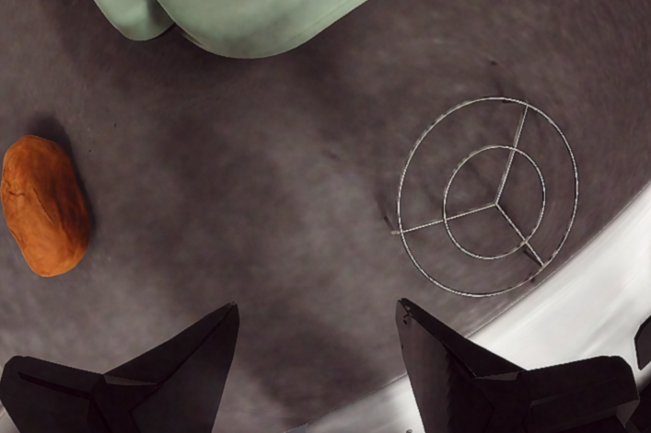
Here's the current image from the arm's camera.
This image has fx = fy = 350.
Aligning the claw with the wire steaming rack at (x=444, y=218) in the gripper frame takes 63 mm to the right and 20 mm up.
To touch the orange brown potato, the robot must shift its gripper 165 mm to the left, 35 mm up and 53 mm forward.
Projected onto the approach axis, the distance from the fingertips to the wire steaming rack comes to 51 mm.
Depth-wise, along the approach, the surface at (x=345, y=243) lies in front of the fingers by 84 mm.
